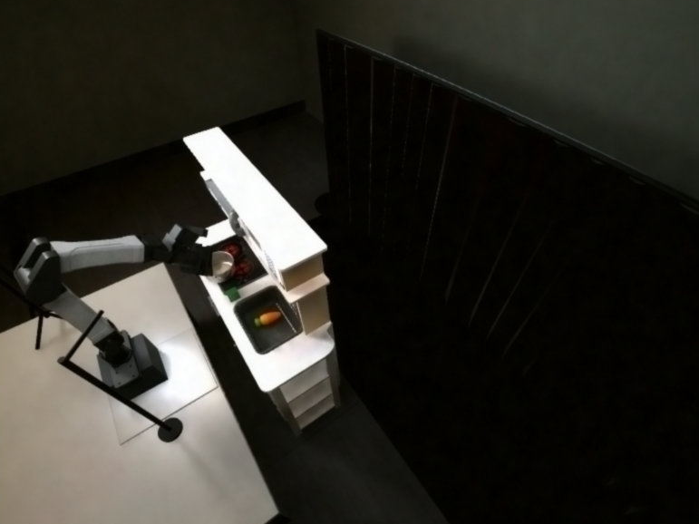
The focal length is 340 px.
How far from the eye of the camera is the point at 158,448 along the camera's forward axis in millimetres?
1018

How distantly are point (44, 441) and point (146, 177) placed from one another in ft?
7.107

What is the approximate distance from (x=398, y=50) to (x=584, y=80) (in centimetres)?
108.6

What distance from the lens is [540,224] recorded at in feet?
3.834

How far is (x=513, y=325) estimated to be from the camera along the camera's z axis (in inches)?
59.41

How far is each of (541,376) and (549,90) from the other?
119.2cm

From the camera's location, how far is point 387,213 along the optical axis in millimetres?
1891

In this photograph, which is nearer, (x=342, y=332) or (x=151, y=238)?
(x=151, y=238)

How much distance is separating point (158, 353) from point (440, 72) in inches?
73.73

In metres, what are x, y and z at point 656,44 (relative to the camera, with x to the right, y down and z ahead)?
(0.976, -0.682, 1.098)

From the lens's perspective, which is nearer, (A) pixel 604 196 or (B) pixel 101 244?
(B) pixel 101 244

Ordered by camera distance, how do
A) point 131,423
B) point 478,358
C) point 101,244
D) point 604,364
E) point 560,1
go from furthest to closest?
point 478,358
point 560,1
point 604,364
point 131,423
point 101,244

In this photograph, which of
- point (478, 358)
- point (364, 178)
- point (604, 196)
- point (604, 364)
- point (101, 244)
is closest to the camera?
point (101, 244)

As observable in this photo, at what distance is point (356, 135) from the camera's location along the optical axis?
1811 mm

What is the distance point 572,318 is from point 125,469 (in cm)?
150.8

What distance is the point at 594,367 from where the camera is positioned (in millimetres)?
1205

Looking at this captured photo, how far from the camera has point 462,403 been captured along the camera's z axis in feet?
4.847

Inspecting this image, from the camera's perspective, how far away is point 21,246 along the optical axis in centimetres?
220.7

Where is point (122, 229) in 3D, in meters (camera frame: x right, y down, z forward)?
(-1.510, -0.204, 2.329)

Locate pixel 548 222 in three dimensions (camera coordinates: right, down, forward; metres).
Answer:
(0.670, -0.127, 1.139)

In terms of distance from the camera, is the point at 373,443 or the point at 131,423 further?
the point at 373,443

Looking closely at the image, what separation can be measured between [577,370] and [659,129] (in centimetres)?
90.3

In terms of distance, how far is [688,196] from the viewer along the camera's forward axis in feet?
2.540
